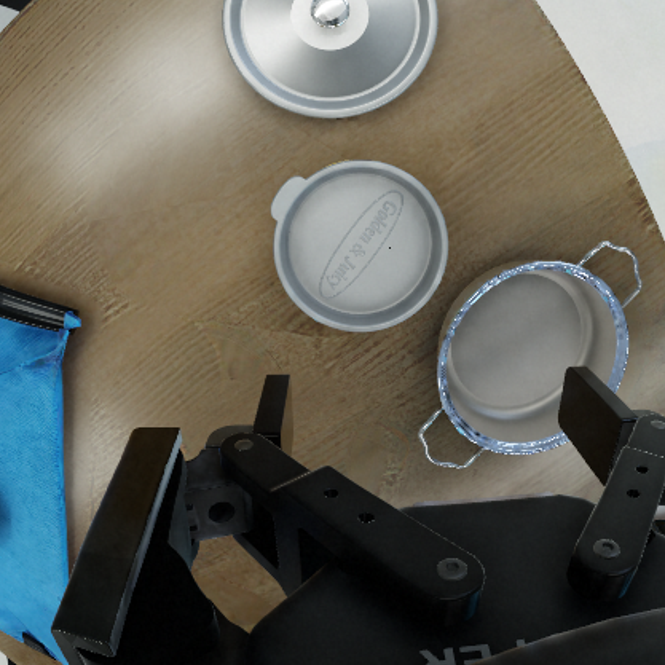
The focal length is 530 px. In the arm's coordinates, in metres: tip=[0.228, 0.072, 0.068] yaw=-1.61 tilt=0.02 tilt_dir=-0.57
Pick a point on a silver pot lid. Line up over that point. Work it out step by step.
Silver pot lid: pixel (302, 32)
Spot straight below the gripper: (393, 299)
Offset right in the picture ≈ -0.041 m
Offset up in the picture ≈ 0.127 m
Picture right, in the arm's axes = (cos(yaw), sin(yaw)) = (cos(-1.61), sin(-1.61)) = (-0.039, -0.999)
Picture up, in the arm's axes = (-sin(yaw), cos(yaw)) = (0.999, -0.039)
Move = offset right × picture right + offset up × picture up = -0.041 × (-0.039, -0.999) + 0.127 × (0.999, -0.039) = (0.128, 0.036) m
New position = tip + move = (0.228, 0.072) + (0.128, 0.036) = (0.356, 0.108) m
Length of the move = √(0.128² + 0.036²) = 0.133 m
Lined up to begin with (within 0.02 m)? 0.133 ≥ 0.02, so no
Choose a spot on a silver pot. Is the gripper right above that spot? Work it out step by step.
Silver pot: pixel (495, 362)
Spot straight below the gripper: (393, 299)
Offset right in the picture ≈ 0.054 m
Offset up in the picture ≈ -0.034 m
Picture right, in the arm's axes = (cos(yaw), sin(yaw)) = (cos(-1.61), sin(-1.61)) = (-0.039, -0.999)
Picture up, in the arm's axes = (-sin(yaw), cos(yaw)) = (0.999, -0.039)
Move = offset right × picture right + offset up × picture up = 0.054 × (-0.039, -0.999) + (-0.034) × (0.999, -0.039) = (-0.036, -0.053) m
New position = tip + move = (0.228, 0.072) + (-0.036, -0.053) = (0.192, 0.019) m
Length of the move = √((-0.036)² + (-0.053)²) = 0.064 m
Lined up (within 0.02 m)? 0.064 ≥ 0.02, so no
